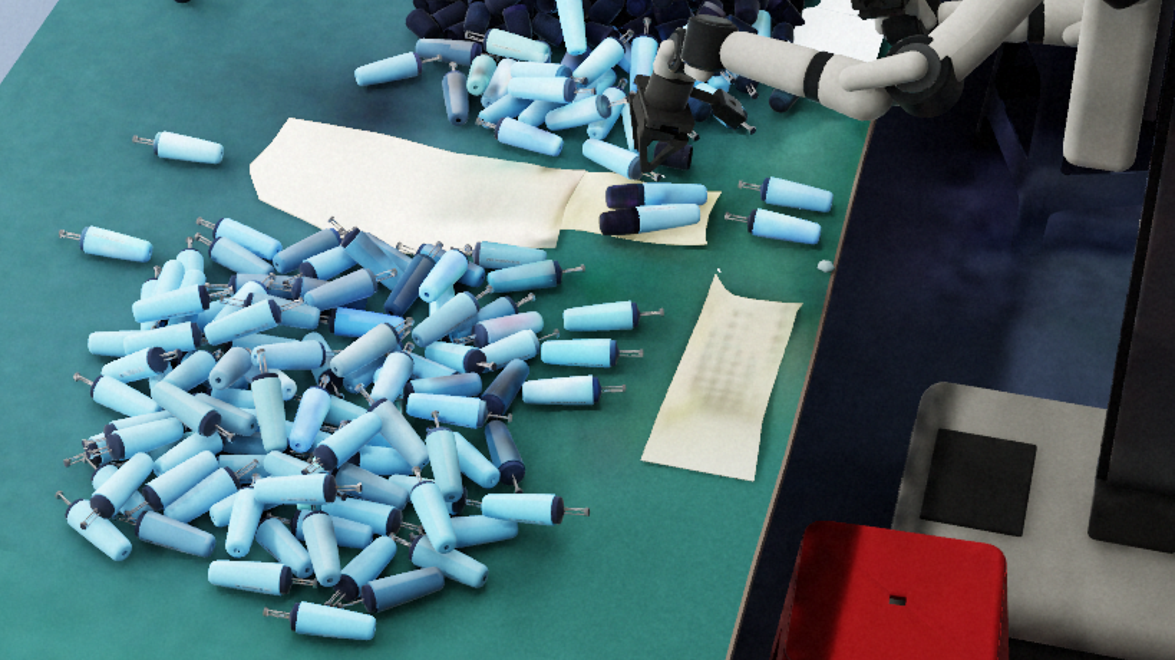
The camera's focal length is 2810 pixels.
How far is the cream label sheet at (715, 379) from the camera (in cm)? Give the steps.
Real size ≈ 12.1 cm
Edge pixels: (678, 367), (768, 396)
Size in pixels = sqrt((768 - 678)^2 + (396 - 367)^2) = 95 px
Distance from the camera = focal length * real size / size in pixels = 2810 * 12.1 / 95 = 357.9 cm
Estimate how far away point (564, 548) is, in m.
3.280
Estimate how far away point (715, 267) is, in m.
3.691
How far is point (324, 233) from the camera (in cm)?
368.1
